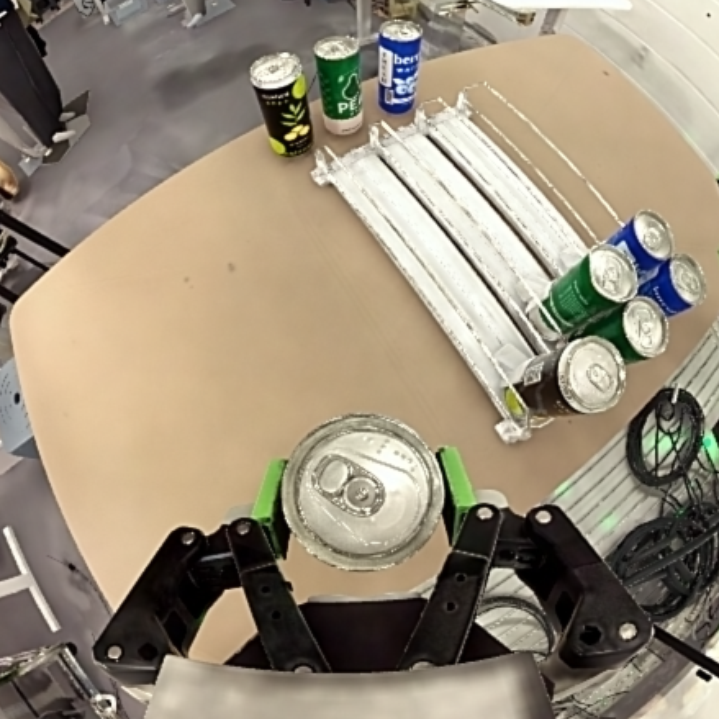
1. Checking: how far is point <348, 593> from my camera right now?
34.4 centimetres
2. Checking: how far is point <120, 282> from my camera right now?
41.5 centimetres
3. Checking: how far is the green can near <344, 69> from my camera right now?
33.1 centimetres
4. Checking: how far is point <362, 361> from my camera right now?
38.8 centimetres
